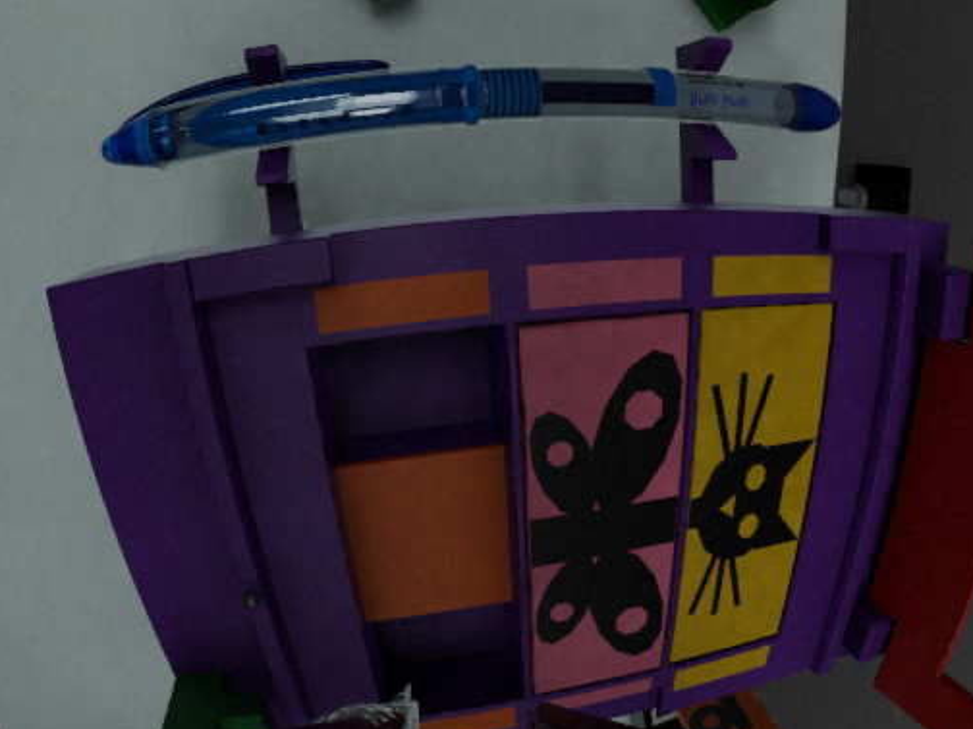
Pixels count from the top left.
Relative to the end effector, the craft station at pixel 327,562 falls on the left.
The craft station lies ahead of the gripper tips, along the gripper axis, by 3.0 cm.
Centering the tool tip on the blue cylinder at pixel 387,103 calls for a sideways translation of 1.5 cm to the left.
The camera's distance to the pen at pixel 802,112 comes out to 10.9 cm.
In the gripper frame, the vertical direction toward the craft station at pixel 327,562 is up.
